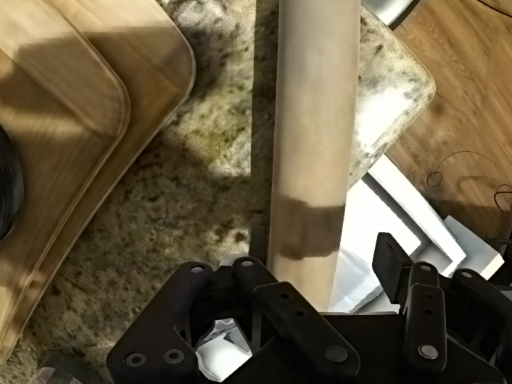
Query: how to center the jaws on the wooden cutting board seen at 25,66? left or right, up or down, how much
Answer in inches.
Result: 7.1 inches to the left and 4.3 inches up to line up with the wooden cutting board seen at 25,66.
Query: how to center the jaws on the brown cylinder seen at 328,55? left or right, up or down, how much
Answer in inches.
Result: 0.0 inches to the right and 3.8 inches up to line up with the brown cylinder.
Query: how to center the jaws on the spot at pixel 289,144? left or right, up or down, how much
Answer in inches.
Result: 0.7 inches to the left and 2.0 inches up to line up with the spot at pixel 289,144.
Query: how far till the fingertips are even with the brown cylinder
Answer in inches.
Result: 0.3 inches in the pointing direction.
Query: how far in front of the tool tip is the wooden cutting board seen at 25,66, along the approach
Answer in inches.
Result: 0.6 inches or so.
